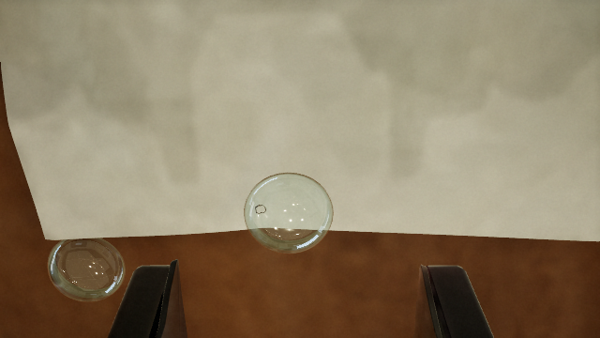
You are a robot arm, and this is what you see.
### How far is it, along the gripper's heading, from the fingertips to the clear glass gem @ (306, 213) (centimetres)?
2.7 centimetres

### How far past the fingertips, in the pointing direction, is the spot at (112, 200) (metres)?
0.031 metres

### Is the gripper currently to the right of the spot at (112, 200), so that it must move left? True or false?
true

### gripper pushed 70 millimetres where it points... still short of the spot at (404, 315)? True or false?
false

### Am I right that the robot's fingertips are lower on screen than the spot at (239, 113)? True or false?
true

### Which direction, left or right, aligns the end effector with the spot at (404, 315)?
right

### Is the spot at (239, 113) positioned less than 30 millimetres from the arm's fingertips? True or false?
false

